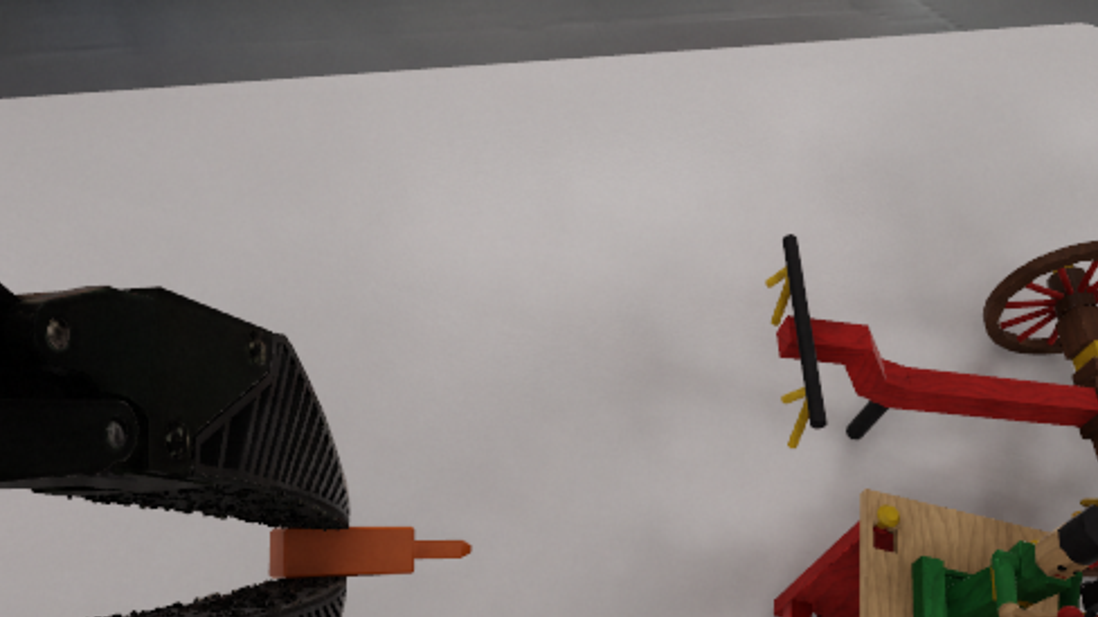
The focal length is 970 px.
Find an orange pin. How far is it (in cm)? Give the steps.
Position in the image: (385, 552)
Endpoints: (270, 552), (469, 552)
Size in the image = 469 - 270 = 199 px
Actual size ~ 4.1 cm
Depth = focal length * actual size / size in the image = 970 * 4.1 / 199 = 20.0 cm
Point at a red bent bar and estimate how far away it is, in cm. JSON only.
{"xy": [1004, 404], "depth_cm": 48.9}
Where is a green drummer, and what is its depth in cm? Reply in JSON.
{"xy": [1020, 584], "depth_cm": 31.6}
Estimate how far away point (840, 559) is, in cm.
39.3
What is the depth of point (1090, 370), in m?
0.521
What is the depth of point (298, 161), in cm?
50.8
